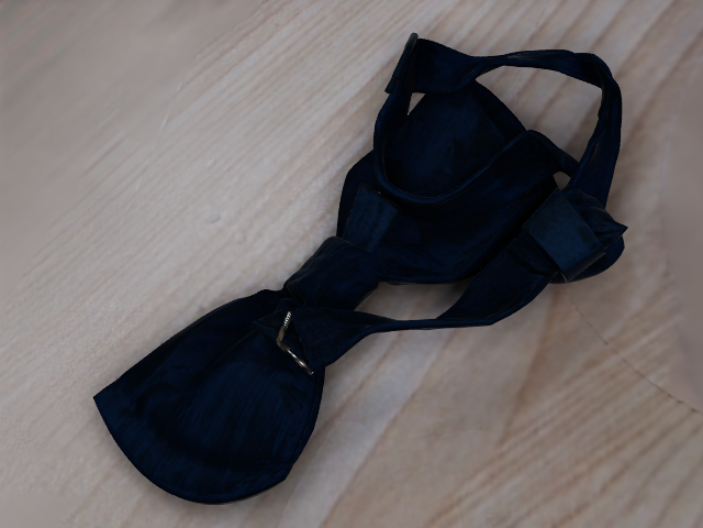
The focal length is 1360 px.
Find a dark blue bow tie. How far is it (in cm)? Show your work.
Position in the image: (459, 175)
Edges: (201, 503), (595, 54)
Size in the image = √((595 − 201)² + (503 − 54)²) = 597 px
Actual size ≈ 13.3 cm
Depth = focal length × actual size / size in the image = 1360 × 13.3 / 597 = 30.3 cm
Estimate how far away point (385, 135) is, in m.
0.307
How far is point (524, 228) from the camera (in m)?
0.294
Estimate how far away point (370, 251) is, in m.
0.304
